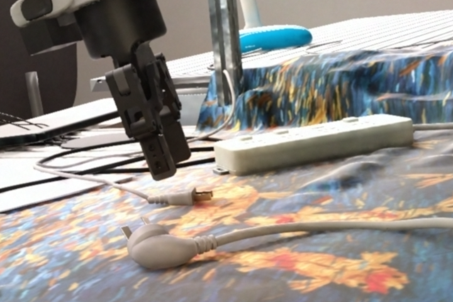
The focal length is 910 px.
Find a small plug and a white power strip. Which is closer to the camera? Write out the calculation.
Small plug: pixel (190, 201), depth ≈ 82.1 cm
White power strip: pixel (286, 150), depth ≈ 92.8 cm
Compare the depths: 82.1 < 92.8
Answer: small plug
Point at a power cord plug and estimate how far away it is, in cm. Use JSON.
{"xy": [151, 241], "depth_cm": 63.3}
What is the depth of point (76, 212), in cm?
85.5
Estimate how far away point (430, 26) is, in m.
1.76
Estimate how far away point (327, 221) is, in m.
0.68
